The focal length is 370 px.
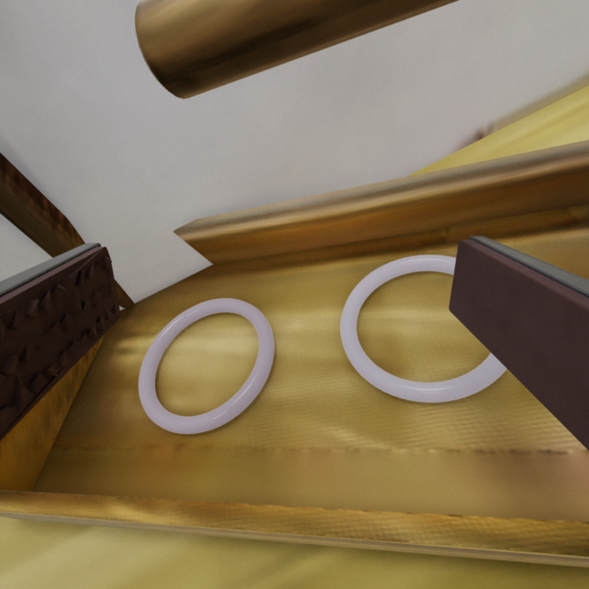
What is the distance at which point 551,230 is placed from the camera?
0.173 meters

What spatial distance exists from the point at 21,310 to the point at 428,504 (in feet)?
0.421

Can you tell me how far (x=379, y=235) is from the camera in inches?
7.97

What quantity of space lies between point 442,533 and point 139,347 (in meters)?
0.173

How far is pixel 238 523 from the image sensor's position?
11.0 cm

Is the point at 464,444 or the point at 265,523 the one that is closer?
the point at 265,523

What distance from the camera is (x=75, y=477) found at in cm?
17.2

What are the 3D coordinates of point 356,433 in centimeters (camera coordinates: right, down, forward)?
(2.4, 5.4, 14.5)

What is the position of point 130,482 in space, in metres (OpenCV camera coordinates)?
(-0.071, 0.082, 0.163)

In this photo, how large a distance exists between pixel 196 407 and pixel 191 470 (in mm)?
28

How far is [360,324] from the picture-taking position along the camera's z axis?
17.5 cm

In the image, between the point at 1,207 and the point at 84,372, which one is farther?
the point at 84,372

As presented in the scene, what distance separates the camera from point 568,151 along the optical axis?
15.7 centimetres

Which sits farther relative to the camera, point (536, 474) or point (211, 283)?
point (211, 283)

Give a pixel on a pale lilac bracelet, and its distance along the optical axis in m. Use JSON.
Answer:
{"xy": [398, 268], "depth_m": 0.179}

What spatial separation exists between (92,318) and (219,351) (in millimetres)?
109

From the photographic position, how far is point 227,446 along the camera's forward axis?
0.159m

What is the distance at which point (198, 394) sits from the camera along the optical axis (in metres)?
0.179
